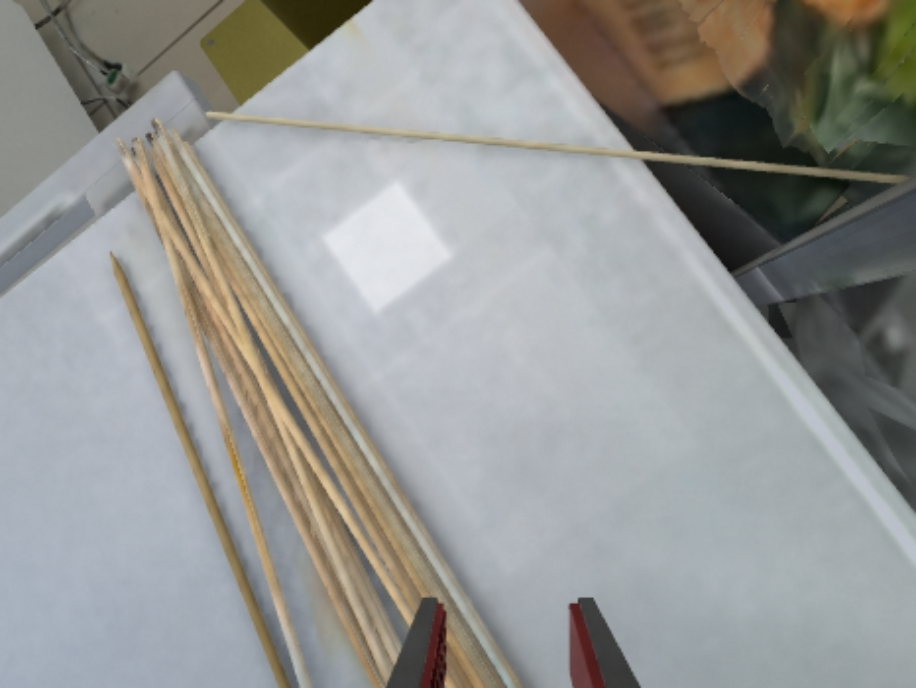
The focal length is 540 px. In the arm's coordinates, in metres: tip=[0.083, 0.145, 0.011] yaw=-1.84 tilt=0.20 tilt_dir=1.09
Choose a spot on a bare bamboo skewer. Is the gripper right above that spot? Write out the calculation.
Bare bamboo skewer: pixel (225, 541)
Going straight down, the gripper lands at: (531, 560)
Offset right in the picture ≈ -0.137 m
Offset up in the picture ≈ 0.002 m
Picture right, in the arm's axes = (cos(yaw), sin(yaw)) = (cos(-1.84), sin(-1.84)) = (-0.266, -0.964)
Picture up, in the arm's axes = (-sin(yaw), cos(yaw)) = (0.964, -0.266)
Move = offset right × picture right + offset up × picture up = -0.137 × (-0.266, -0.964) + 0.002 × (0.964, -0.266) = (0.038, 0.132) m
Target = tip + move = (0.083, 0.145) + (0.038, 0.132) = (0.121, 0.277) m
Distance to move = √(0.038² + 0.132²) = 0.137 m
Lined up (within 0.02 m)? 0.137 ≥ 0.02, so no
